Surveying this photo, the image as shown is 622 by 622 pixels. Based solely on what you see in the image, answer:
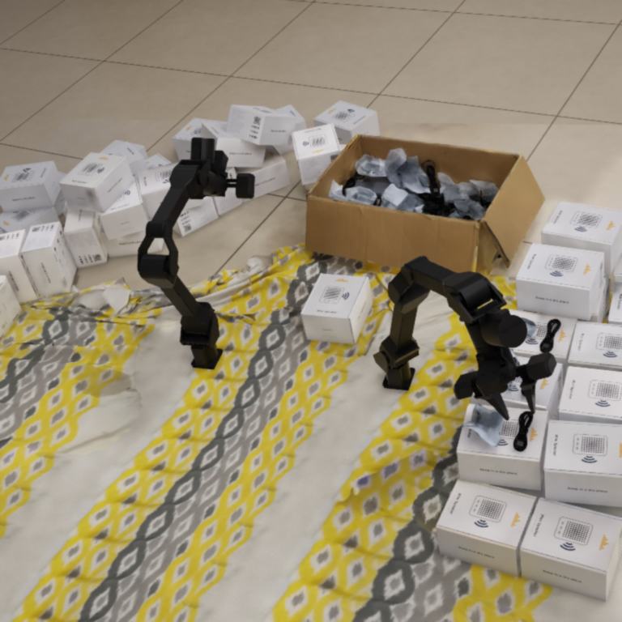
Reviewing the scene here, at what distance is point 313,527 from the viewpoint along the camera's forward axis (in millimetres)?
2055

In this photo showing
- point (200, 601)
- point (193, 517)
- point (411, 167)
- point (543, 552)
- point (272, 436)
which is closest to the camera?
point (543, 552)

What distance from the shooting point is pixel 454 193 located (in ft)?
8.96

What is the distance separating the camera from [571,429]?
1.91m

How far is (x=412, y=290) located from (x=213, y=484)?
24.77 inches

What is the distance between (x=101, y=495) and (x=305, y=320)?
2.105 feet

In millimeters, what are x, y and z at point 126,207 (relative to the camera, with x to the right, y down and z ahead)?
(-519, -291, 2802)

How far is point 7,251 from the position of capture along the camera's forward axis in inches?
108.54

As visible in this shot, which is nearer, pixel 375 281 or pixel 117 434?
pixel 117 434

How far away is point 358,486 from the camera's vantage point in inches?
83.16

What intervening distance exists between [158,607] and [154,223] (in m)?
0.82

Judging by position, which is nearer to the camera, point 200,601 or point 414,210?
point 200,601

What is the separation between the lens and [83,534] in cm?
215.2

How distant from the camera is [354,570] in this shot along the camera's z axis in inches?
77.14

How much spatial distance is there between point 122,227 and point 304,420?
90.0cm

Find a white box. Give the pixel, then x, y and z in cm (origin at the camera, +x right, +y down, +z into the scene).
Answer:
[45,188], at (-80.0, -37.0, 299.7)

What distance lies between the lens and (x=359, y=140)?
2851mm

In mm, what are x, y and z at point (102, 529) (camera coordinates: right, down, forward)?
(-452, 473, 2152)
